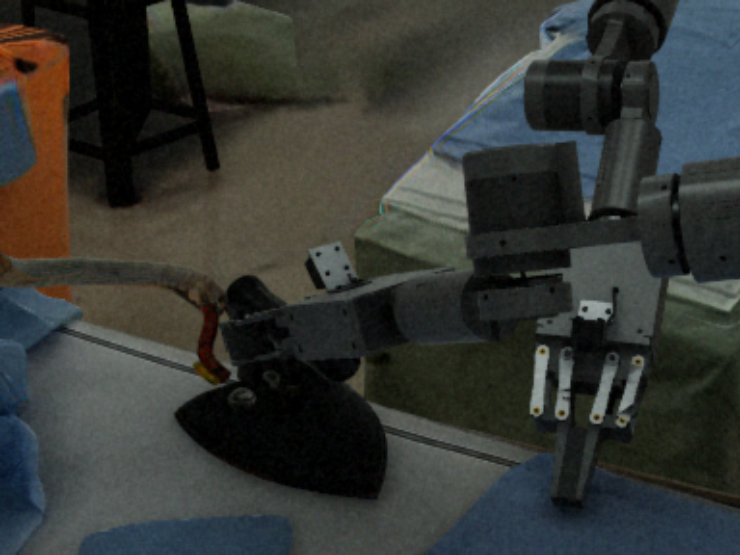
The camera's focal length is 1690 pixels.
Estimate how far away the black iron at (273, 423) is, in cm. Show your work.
True span ≈ 17.1 cm
Edge pixels: (175, 418), (383, 430)
Apparent span = sqrt((383 - 175)^2 + (430 - 418)^2) = 208 px
Depth = focal length * true span / apparent span = 1690 * 17.1 / 208 = 138.9 cm
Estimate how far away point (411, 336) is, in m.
1.11
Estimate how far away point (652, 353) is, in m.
1.28
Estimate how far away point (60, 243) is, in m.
3.19
